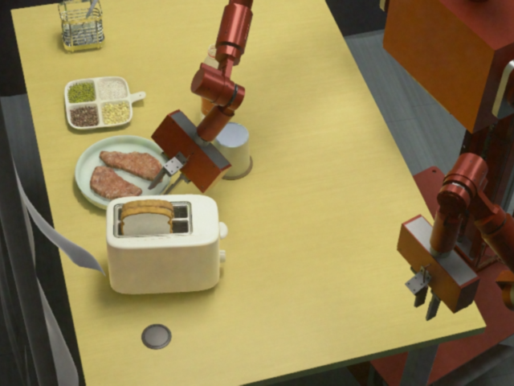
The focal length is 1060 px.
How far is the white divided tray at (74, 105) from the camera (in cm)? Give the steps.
Actual span ~ 18.2 cm
Edge pixels: (65, 106), (145, 97)
Span in the image = sqrt((145 - 65)**2 + (106 - 97)**2) = 81 px
Depth = focal length * actual span / span in the image = 1060 * 18.2 / 81 = 238.2 cm
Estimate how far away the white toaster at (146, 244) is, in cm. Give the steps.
Actual span ~ 21.3 cm
Edge pixels: (106, 246), (219, 241)
Span in the image = sqrt((219 - 106)**2 + (246 - 241)**2) = 113 px
Depth = focal length * actual span / span in the image = 1060 * 21.3 / 113 = 199.8 cm
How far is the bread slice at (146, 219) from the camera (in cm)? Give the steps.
Actual span ~ 9.5 cm
Edge pixels: (121, 221), (171, 219)
Span in the image = sqrt((171 - 121)**2 + (221 - 219)**2) = 50 px
Depth = focal length * actual span / span in the image = 1060 * 9.5 / 50 = 201.4 cm
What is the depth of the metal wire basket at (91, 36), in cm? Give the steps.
Actual span ~ 10.1 cm
Edge pixels: (61, 27), (101, 22)
Span in the image = sqrt((101 - 61)**2 + (27 - 22)**2) = 40 px
Depth = focal length * actual span / span in the image = 1060 * 10.1 / 40 = 267.6 cm
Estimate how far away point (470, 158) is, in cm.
172.0
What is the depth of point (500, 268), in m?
2.863
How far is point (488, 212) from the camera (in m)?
1.721
